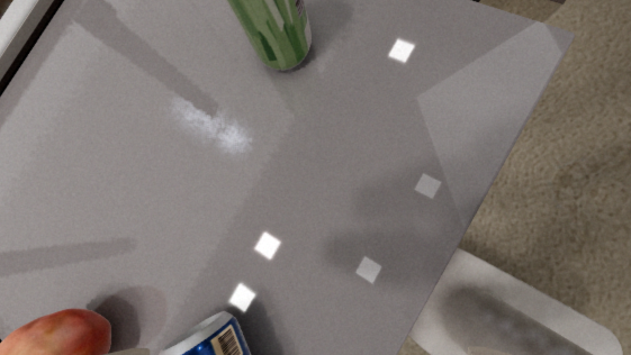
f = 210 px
The distance between the lens and the point at column 548, row 196 is 36.7 inches.
Looking through the camera, the point at column 90, row 329 is about 7.8 inches away.
The depth of the point at column 546, row 220 is 36.1 inches.
From the lens, the point at column 522, row 60 is about 8.3 inches away.
distance from the point at column 546, row 220 to the point at column 535, row 249 is roughly 5.4 inches
Measured in 3D, the distance from the point at column 163, row 125 to the point at column 548, row 196 is 55.2 inches.
Comparing the point at column 163, row 125 with the point at column 535, row 249, the nearer to the camera is the point at column 163, row 125.
From the point at column 90, row 329 to the point at column 116, row 316 it is 1.3 inches.
